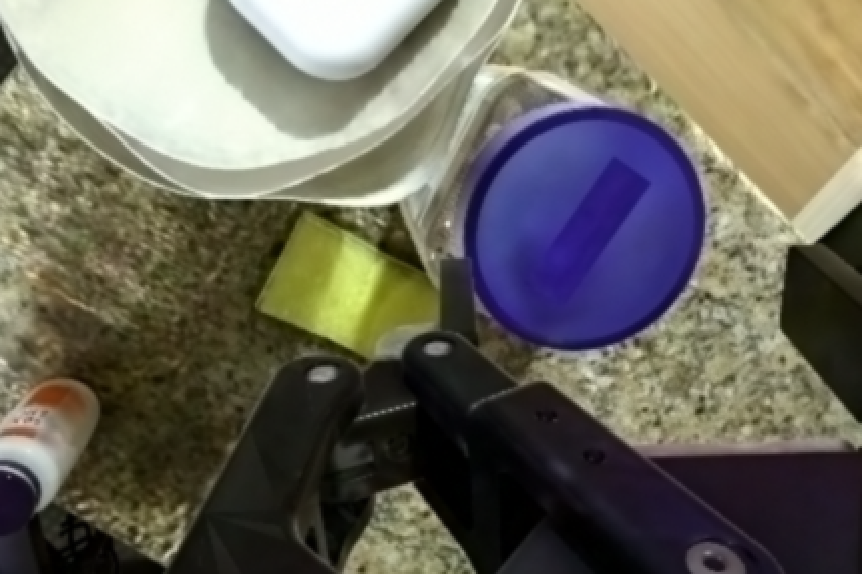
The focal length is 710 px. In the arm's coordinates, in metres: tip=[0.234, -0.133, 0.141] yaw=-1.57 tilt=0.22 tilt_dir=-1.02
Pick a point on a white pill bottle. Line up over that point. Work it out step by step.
White pill bottle: at (19, 446)
Spot straight below the gripper: (492, 174)
Gap right in the image: about -0.253 m
Gap up in the image: about -0.146 m
Image right, in the arm's axes = (cos(yaw), sin(yaw)) = (cos(-1.57), sin(-1.57)) = (0.001, -1.000)
Image up, in the arm's axes = (-sin(yaw), cos(yaw)) = (1.000, 0.001)
Move = gap right * image right + gap up * image up = -0.253 * (0.001, -1.000) + (-0.146) * (1.000, 0.001) = (-0.146, 0.253) m
Goal = tip + move = (0.234, -0.133) + (-0.146, 0.253) = (0.088, 0.120) m
Length of the move = sqrt((-0.146)^2 + 0.253^2) = 0.292 m
Lined up already (within 0.02 m)? 0.292 >= 0.02, so no
